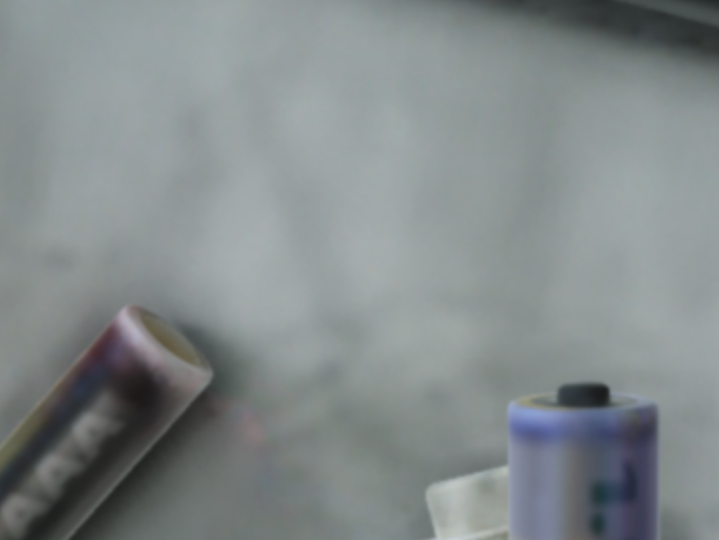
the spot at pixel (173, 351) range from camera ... 13.8 cm
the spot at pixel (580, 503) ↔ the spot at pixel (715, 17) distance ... 5.3 cm
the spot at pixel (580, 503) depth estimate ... 9.6 cm
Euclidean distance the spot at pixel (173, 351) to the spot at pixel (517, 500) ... 4.8 cm
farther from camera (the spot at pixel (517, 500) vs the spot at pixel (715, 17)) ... The spot at pixel (715, 17)
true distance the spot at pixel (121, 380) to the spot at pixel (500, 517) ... 3.6 cm
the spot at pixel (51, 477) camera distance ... 13.7 cm
